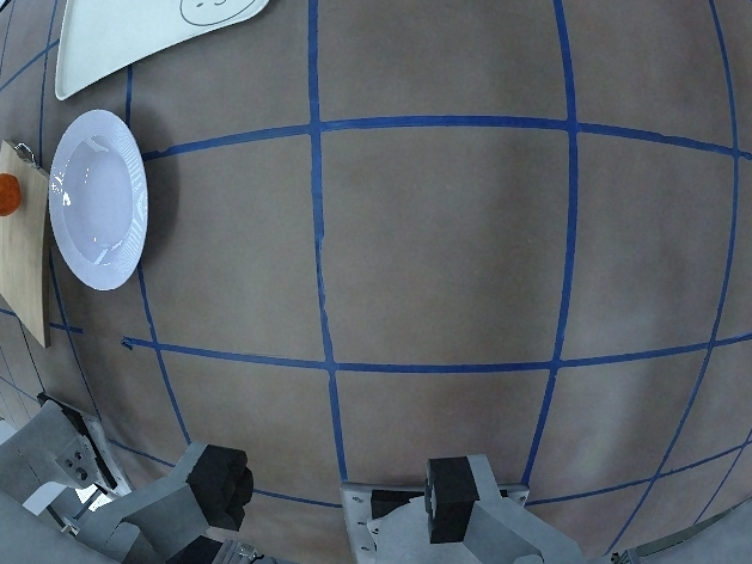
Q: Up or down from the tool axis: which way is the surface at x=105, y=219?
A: up
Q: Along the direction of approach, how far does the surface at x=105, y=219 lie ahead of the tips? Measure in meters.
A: 0.284m
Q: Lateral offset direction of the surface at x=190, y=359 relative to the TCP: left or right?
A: left
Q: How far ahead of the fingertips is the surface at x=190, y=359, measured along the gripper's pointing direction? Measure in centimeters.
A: 28.1cm
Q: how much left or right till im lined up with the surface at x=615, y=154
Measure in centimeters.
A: right 23.5cm
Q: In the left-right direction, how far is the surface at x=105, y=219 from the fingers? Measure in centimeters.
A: left 34.0cm
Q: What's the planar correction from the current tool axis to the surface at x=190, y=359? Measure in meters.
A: left 0.228m, then down 0.130m
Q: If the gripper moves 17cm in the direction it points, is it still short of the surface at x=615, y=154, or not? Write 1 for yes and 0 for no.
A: 1
